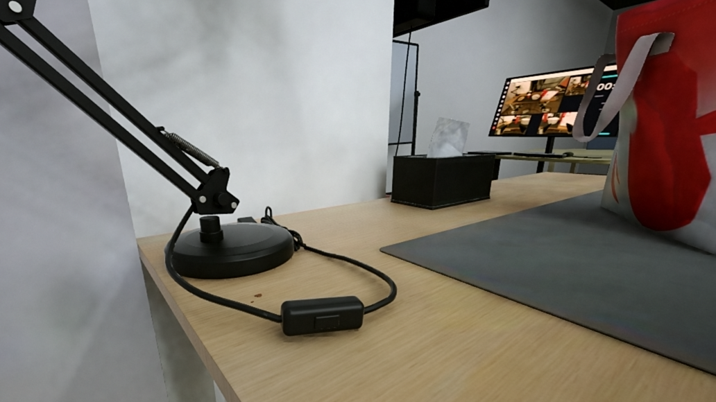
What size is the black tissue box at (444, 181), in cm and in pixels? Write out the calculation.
Physical size: about 22.1 cm
Edges: (392, 183), (491, 180)
Size in the image = sqrt((491 - 392)^2 + (183 - 180)^2) = 99 px
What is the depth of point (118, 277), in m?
0.42
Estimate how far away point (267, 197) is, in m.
0.58
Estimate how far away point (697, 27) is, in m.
0.36
